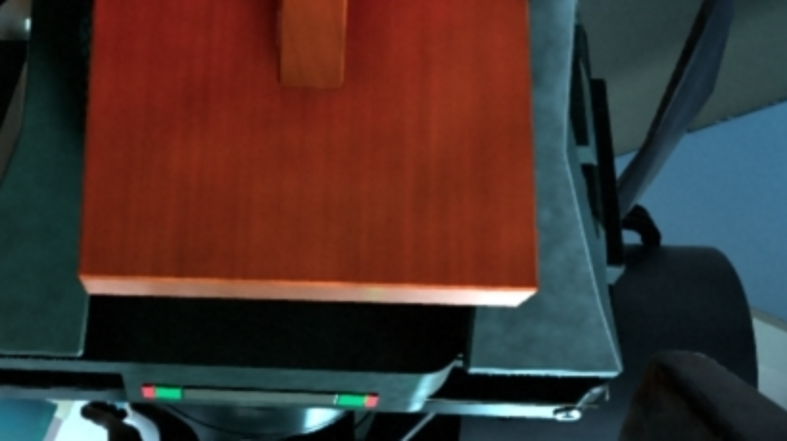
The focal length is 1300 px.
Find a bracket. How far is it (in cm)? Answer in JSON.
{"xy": [240, 64], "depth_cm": 11.8}
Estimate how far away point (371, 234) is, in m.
0.11
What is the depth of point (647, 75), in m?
1.40
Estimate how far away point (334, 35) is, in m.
0.12
